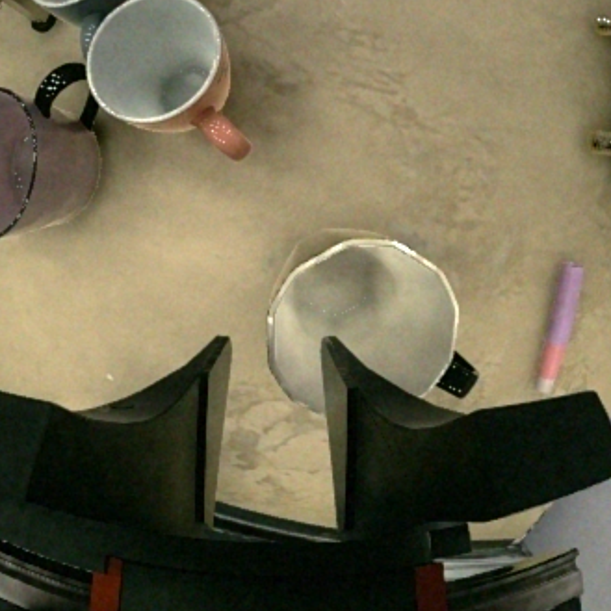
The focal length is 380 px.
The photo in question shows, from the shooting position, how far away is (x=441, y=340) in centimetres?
16.9

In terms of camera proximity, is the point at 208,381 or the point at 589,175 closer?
the point at 208,381

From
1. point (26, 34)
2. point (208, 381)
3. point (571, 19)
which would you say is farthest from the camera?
point (571, 19)

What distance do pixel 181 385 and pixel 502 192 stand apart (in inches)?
10.45

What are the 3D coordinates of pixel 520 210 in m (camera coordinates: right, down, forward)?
(0.172, -0.070, 0.258)

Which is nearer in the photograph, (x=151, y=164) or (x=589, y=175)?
(x=151, y=164)

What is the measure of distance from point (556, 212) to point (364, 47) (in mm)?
203

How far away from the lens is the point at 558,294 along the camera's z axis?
272mm

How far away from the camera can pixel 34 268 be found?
0.248 m

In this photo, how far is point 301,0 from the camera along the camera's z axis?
20.3cm

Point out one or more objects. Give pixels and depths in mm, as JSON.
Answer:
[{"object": "marker", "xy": [548, 376], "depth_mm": 286}, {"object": "orange cup", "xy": [186, 71], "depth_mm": 208}]

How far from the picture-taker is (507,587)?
30 mm

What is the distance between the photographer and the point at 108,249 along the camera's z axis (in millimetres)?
248

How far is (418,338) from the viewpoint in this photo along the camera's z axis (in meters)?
0.191

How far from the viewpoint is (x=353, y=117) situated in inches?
9.13

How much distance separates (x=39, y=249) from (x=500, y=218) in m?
0.362

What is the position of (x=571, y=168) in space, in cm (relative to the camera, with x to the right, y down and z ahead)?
(22.8, -10.8, 25.0)

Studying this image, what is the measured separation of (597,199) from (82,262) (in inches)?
17.20
